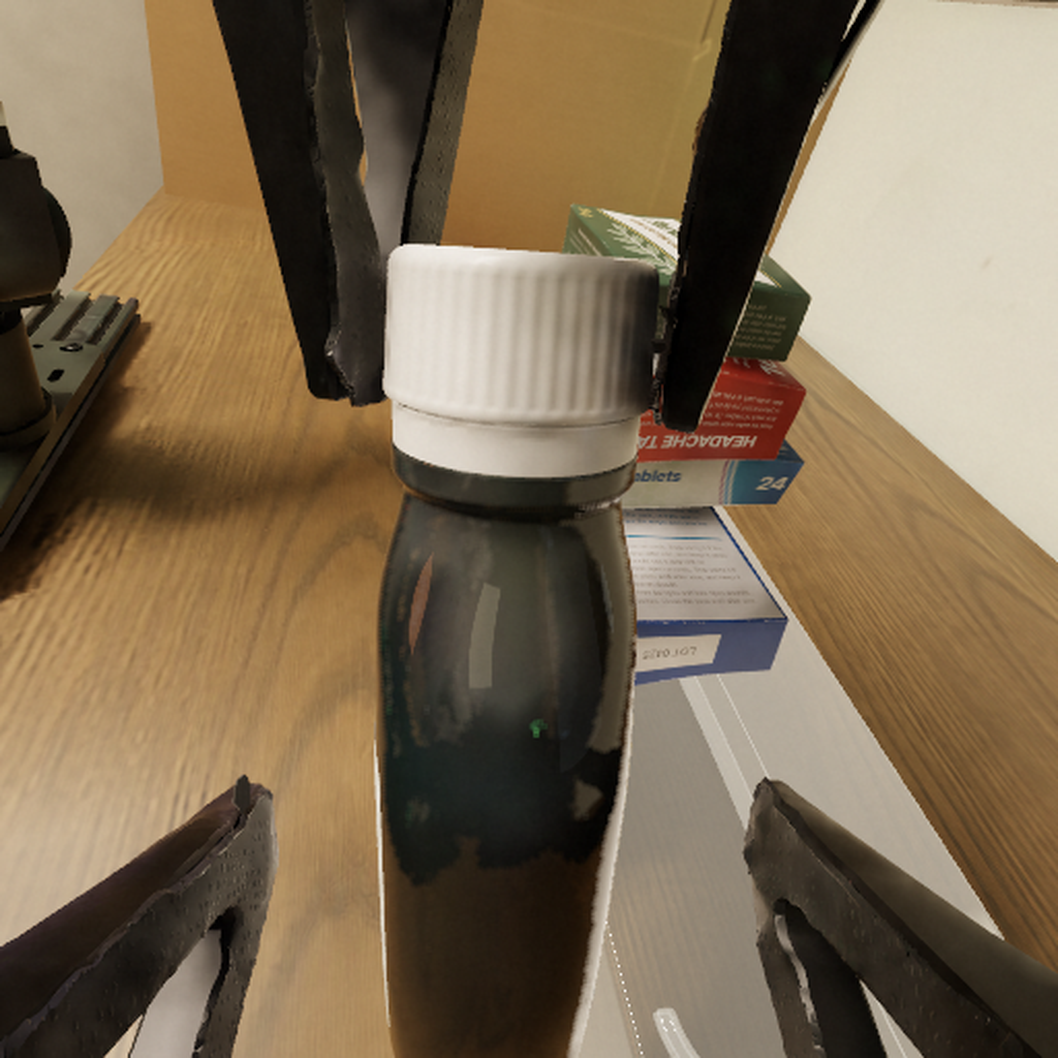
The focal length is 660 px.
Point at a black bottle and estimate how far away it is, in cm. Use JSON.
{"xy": [530, 697], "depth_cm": 6.8}
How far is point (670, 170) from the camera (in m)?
0.86
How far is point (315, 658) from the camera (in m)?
0.32
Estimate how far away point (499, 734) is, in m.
0.07
